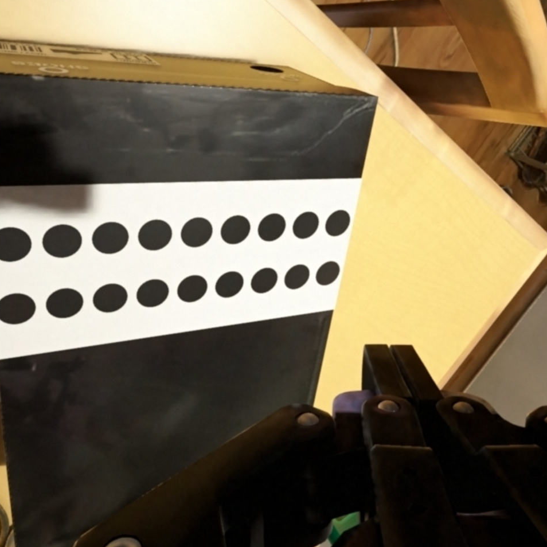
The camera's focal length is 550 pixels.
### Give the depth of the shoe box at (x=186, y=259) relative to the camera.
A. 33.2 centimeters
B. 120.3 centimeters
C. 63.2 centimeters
A. 33.2 centimeters

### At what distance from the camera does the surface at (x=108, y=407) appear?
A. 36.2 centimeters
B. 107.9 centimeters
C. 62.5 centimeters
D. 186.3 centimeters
A. 36.2 centimeters

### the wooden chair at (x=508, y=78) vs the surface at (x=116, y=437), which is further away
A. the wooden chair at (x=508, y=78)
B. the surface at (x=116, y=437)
A. the wooden chair at (x=508, y=78)

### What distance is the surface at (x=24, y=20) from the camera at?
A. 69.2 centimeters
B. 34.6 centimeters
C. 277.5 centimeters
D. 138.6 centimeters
B. 34.6 centimeters

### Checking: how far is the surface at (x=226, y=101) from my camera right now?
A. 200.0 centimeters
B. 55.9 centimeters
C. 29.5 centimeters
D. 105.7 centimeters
C. 29.5 centimeters

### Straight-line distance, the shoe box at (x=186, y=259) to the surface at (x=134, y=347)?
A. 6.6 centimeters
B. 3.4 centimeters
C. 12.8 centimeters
A. 6.6 centimeters

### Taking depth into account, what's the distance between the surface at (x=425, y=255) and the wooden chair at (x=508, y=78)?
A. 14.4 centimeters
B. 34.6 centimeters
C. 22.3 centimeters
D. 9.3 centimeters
C. 22.3 centimeters

